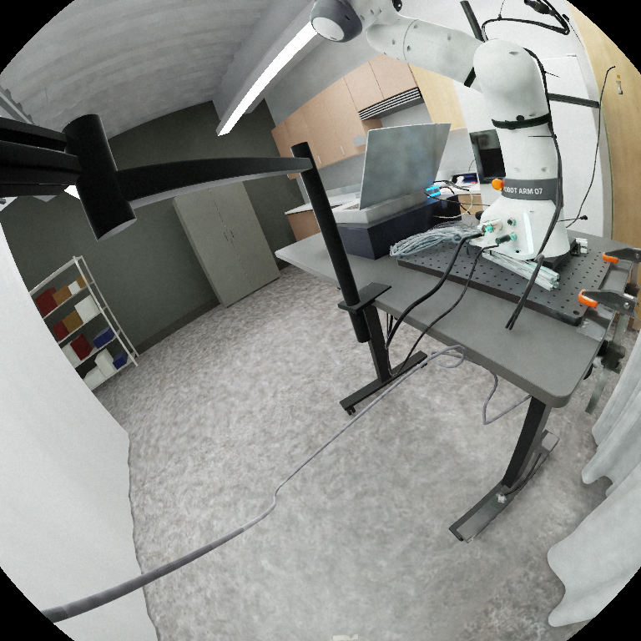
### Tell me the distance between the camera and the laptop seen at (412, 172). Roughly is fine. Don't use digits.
Twenty-eight inches

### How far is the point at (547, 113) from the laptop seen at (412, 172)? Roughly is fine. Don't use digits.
Nineteen inches

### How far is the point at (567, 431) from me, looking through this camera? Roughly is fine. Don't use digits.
Thirty-five inches

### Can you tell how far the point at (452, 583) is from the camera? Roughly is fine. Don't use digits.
Twenty-four inches

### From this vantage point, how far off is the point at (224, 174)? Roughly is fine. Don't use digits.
Eight inches

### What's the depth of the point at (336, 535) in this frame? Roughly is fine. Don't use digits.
Thirty-seven inches

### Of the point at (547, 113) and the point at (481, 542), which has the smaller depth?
The point at (547, 113)

